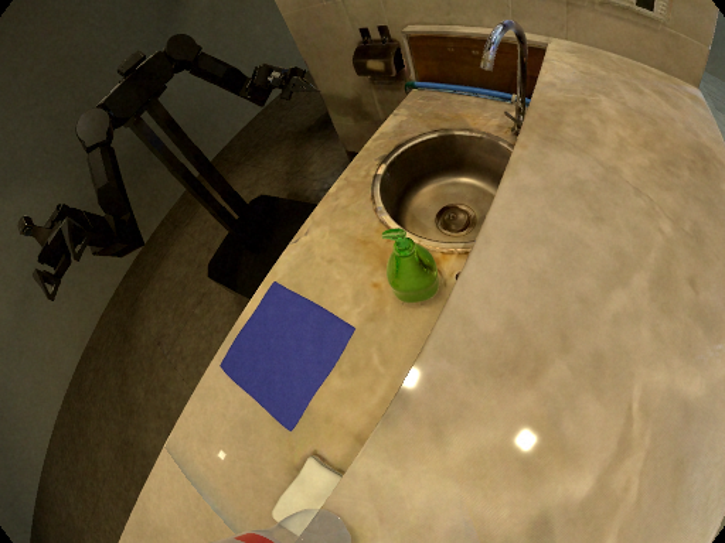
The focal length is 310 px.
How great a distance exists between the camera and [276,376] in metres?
0.552

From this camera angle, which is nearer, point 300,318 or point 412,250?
point 412,250

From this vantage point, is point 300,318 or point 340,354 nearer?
point 340,354

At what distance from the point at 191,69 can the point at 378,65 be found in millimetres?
657

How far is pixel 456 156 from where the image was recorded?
0.799 meters

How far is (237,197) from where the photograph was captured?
1309 millimetres

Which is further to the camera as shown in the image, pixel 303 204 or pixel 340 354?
pixel 303 204

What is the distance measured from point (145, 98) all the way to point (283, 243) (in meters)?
0.973

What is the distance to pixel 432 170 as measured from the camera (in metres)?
0.847

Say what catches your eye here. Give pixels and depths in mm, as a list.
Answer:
- blue water pipe (479, 91): 771 mm
- sink drain strainer (451, 217): 790 mm
- chrome tap spout (503, 27): 379 mm
- green soap pump bottle (422, 273): 472 mm
- dark wall tissue box (377, 57): 842 mm
- blue cloth (289, 328): 597 mm

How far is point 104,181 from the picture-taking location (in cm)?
62.9

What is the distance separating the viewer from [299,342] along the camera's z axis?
574mm

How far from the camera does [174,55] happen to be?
0.699 meters

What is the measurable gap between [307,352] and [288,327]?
0.241 feet

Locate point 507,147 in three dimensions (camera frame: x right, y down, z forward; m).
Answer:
(0.363, -0.310, 0.661)

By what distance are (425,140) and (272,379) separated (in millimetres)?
694

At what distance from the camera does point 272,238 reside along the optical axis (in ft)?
5.135

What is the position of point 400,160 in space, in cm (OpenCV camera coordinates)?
(10.0, -29.6, 77.3)
